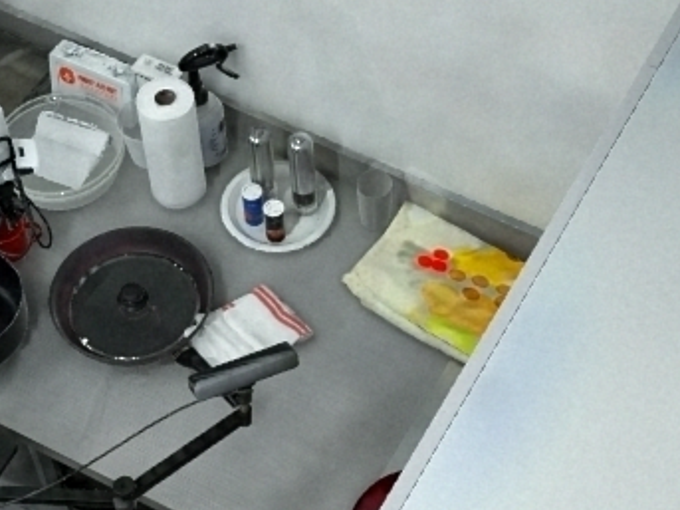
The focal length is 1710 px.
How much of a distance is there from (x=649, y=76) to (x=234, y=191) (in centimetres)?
160.8

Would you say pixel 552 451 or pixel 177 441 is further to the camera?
pixel 177 441

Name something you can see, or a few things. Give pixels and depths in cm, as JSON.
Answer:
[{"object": "dark frying pan", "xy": [64, 288], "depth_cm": 332.4}, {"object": "white paper towel roll", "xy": [181, 151], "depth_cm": 331.4}]

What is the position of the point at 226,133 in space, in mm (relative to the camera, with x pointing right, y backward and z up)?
(-235, -3567, 252)

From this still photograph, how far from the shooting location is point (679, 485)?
1656 millimetres

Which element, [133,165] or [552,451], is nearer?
[552,451]

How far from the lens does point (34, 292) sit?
3348 millimetres

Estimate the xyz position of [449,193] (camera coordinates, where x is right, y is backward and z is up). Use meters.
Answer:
(0.214, -3.341, 0.121)

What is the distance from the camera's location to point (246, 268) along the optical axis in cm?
336.9

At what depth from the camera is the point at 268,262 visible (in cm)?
337.6

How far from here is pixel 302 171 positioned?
10.881 ft

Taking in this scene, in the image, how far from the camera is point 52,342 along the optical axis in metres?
3.282

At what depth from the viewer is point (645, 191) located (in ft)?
6.117

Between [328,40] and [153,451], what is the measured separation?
2.695 feet

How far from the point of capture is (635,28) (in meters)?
2.739

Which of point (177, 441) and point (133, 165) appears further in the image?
point (133, 165)

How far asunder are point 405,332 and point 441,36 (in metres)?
0.600

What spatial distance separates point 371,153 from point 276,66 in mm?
257
